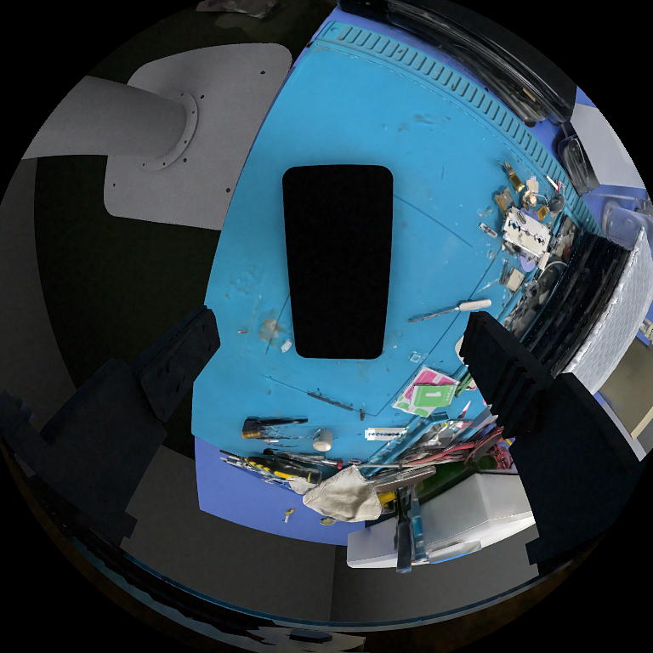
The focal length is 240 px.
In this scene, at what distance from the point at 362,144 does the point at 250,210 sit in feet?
0.254

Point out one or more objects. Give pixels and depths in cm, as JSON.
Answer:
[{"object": "bubble wrap", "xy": [589, 371], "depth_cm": 9.2}, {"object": "white cloth rag", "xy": [324, 499], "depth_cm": 23.1}, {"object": "stacked black phone", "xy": [548, 360], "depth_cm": 11.8}]

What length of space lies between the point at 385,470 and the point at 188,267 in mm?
1051

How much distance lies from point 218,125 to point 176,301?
850 mm

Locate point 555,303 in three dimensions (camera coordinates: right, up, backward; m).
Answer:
(0.175, 0.017, -0.124)

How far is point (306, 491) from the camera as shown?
0.827ft

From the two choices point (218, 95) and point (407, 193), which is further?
point (218, 95)

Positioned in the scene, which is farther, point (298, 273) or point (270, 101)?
point (270, 101)

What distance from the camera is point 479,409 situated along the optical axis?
198mm

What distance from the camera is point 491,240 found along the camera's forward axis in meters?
0.124

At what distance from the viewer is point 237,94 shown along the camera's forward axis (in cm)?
35.8

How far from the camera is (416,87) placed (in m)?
0.083

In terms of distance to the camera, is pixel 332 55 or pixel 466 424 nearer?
pixel 332 55

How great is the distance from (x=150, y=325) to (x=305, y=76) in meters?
1.407

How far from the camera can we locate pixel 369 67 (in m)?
0.079

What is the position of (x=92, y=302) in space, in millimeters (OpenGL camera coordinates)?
(-1568, 162, -1055)

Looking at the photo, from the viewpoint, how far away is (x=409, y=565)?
14.2cm

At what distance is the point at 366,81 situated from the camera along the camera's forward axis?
0.085 metres
